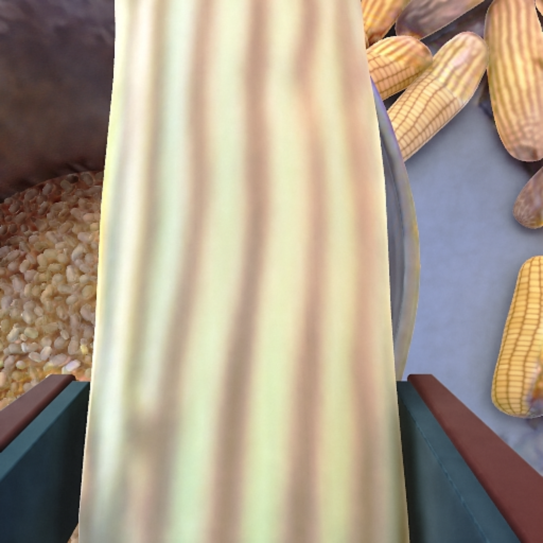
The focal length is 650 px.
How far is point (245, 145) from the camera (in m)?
0.094
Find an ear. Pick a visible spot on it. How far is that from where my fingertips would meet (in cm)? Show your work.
Where the fingertips would meet: at (242, 431), depth ≈ 10.9 cm
Ear: at (416, 128), depth ≈ 56.1 cm
Forward = object depth - fingertip depth = 56.1 - 10.9 = 45.2 cm
Right of the fingertips ≈ 13.0 cm
Down from the fingertips ≈ -15.1 cm
Straight-line distance = √(forward² + right² + down²) = √(45.2² + 13.0² + (-15.1)²) = 49.4 cm
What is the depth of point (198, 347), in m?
0.085
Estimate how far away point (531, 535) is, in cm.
5.8
